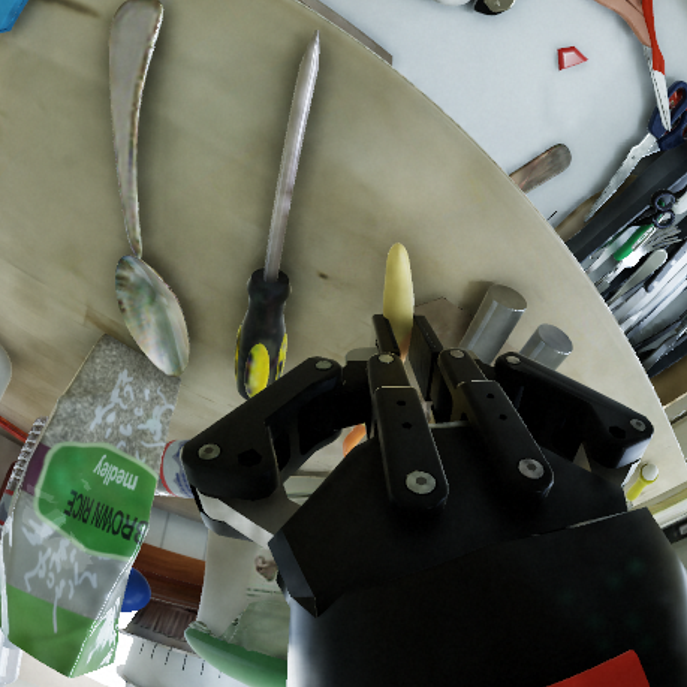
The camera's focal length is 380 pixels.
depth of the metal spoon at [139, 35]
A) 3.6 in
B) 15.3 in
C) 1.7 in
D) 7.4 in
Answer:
A) 3.6 in
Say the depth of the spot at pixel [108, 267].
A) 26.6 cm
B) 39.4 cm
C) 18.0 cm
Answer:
C) 18.0 cm
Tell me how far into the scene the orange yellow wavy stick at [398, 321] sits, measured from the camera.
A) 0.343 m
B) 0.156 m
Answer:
B) 0.156 m
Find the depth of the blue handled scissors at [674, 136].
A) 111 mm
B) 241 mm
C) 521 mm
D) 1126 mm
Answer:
B) 241 mm
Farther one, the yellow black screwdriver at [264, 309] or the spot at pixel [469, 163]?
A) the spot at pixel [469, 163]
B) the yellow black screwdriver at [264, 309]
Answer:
B) the yellow black screwdriver at [264, 309]
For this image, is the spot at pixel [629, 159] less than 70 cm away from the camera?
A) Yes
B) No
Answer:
A) Yes
